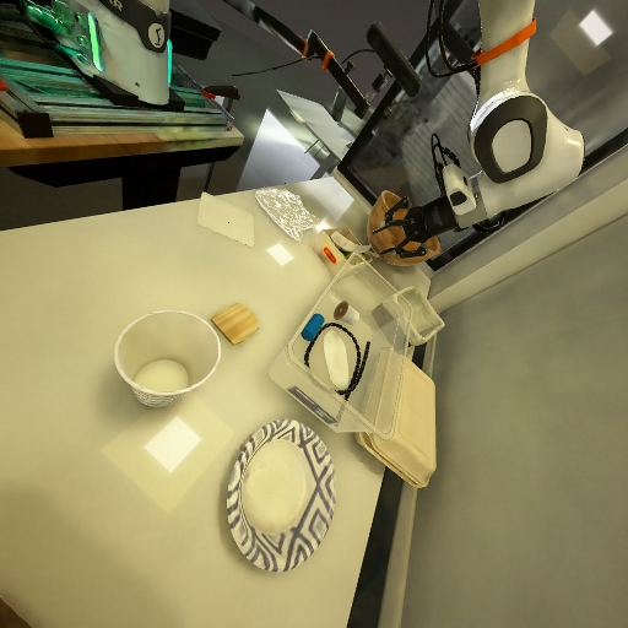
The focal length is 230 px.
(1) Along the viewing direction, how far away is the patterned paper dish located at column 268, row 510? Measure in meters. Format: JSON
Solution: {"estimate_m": 0.299}
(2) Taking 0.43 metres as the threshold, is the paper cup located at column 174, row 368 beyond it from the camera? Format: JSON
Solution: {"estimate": false}
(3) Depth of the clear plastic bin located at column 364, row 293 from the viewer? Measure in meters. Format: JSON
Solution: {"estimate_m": 0.584}
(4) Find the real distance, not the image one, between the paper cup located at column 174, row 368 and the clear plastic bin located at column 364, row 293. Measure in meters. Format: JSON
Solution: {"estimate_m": 0.433}
